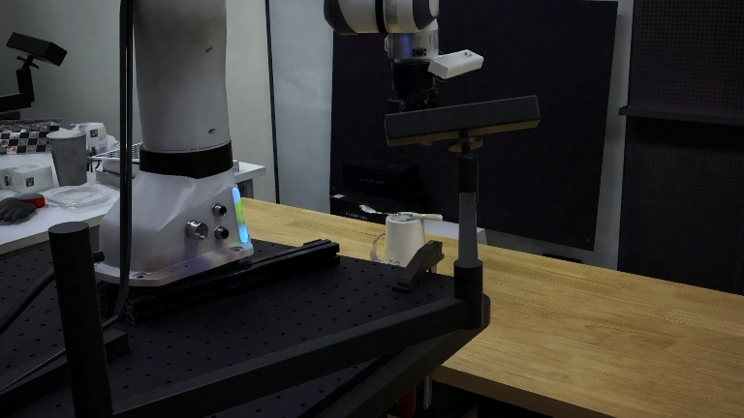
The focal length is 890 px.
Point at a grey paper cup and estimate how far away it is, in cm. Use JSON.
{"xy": [66, 140], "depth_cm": 222.4}
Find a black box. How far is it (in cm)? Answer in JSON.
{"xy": [390, 174], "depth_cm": 246.7}
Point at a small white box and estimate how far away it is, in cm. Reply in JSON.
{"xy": [39, 178], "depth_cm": 224.8}
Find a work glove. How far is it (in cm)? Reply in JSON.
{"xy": [26, 207], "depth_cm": 204.9}
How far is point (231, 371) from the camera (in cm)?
67.8
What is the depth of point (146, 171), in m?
1.117
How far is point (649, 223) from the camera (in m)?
2.220
